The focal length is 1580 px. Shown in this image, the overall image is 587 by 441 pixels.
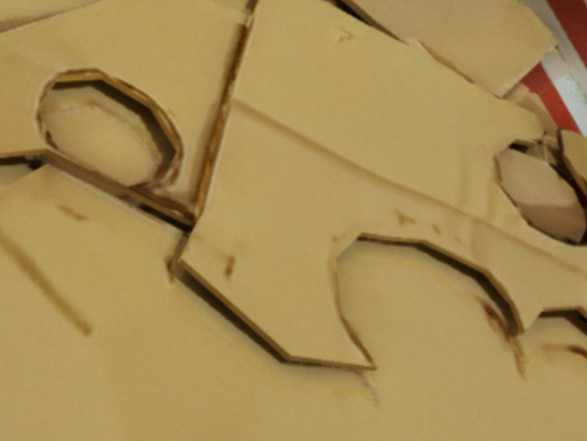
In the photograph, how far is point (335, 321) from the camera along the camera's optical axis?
637 millimetres

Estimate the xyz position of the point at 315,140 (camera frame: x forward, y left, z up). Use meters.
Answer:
(0.706, -0.010, 0.036)

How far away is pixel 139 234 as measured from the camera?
0.625 m

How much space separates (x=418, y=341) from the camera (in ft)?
2.180

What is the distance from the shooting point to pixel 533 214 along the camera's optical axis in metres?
0.767

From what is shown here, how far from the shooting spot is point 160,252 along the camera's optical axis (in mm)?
624

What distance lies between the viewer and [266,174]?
2.204 ft

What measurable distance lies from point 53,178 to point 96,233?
0.095 ft

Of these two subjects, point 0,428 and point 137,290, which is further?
point 137,290

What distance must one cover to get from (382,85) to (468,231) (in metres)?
0.091

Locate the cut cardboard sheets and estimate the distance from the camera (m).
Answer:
[345,119], 0.728 m

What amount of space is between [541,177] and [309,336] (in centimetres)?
21.5

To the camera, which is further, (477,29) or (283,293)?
(477,29)

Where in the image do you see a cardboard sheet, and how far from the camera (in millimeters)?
(161, 40), 707 millimeters

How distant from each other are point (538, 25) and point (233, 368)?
36.9 centimetres

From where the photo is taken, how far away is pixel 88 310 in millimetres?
590

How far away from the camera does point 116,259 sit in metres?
0.611

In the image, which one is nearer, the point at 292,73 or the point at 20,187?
the point at 20,187

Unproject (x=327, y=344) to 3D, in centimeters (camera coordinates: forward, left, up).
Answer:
(62.7, -1.4, -4.9)
